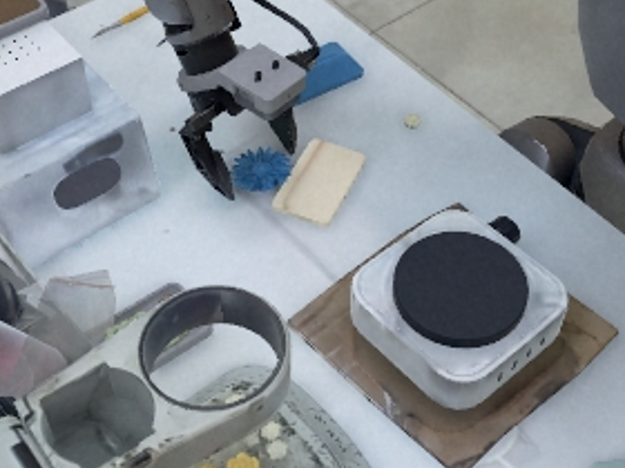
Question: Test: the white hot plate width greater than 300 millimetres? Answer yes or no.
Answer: no

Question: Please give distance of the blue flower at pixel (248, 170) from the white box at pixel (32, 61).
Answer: 211 millimetres

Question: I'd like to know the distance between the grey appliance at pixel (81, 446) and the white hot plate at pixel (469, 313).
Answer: 321 millimetres

